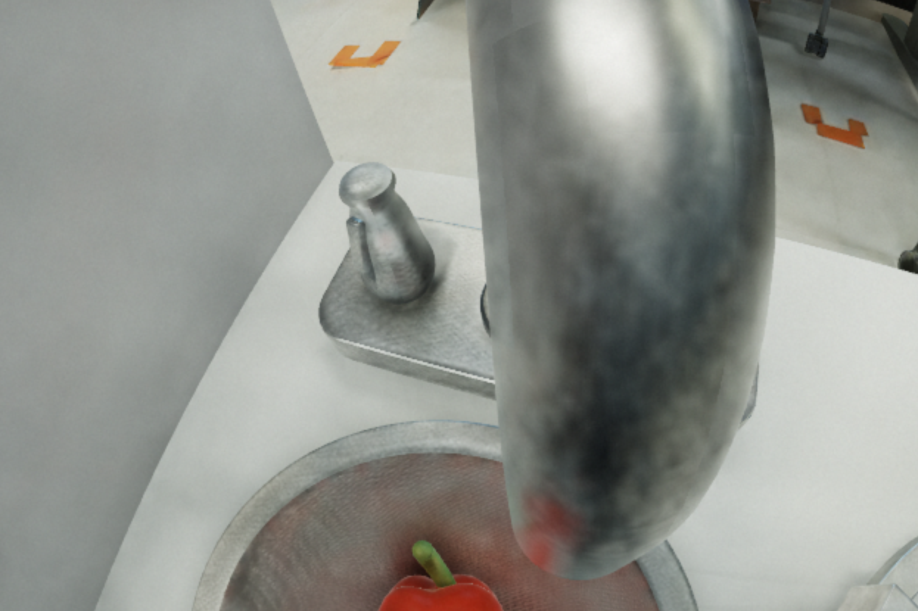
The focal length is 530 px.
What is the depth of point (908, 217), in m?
0.712
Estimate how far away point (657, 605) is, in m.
0.129
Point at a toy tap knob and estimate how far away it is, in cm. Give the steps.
Position in the image: (386, 240)
Edge pixels: (350, 250), (415, 218)
Size in the image = √((415 − 350)² + (250 − 218)²) = 72 px
Real size ≈ 2.3 cm
Distance from the camera = focal length × real size / size in the image = 530 × 2.3 / 72 = 16.9 cm
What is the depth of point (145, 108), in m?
0.142
